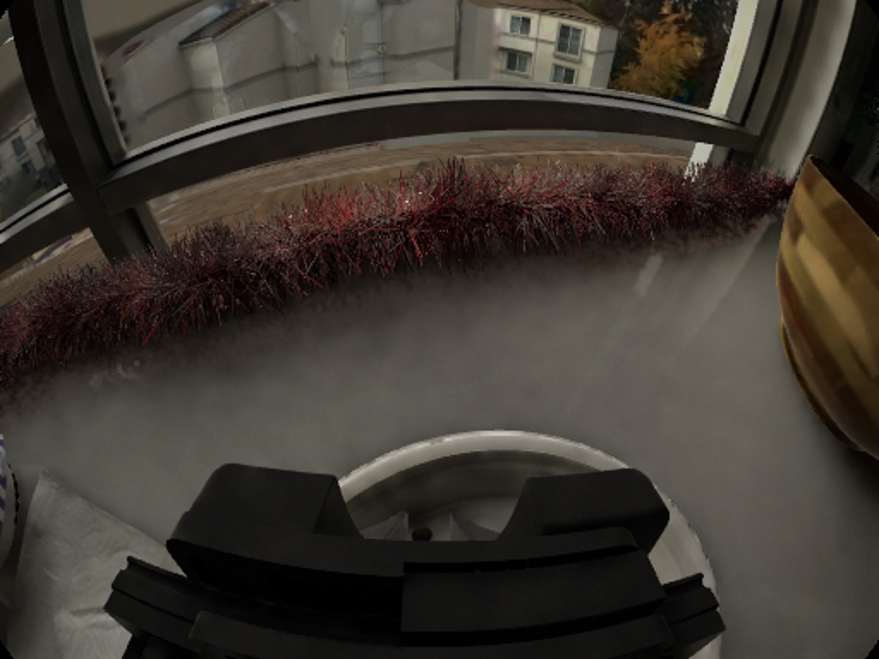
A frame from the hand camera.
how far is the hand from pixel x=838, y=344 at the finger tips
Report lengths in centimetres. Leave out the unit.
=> 27.0
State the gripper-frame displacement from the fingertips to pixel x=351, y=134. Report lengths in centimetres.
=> left 9.1, up 19.7, forward 32.9
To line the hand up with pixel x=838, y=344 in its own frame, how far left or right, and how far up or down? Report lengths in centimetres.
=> right 26.1, up 7.0
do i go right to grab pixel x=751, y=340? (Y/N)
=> Y
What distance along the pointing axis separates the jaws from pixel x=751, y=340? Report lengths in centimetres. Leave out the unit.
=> 10.8
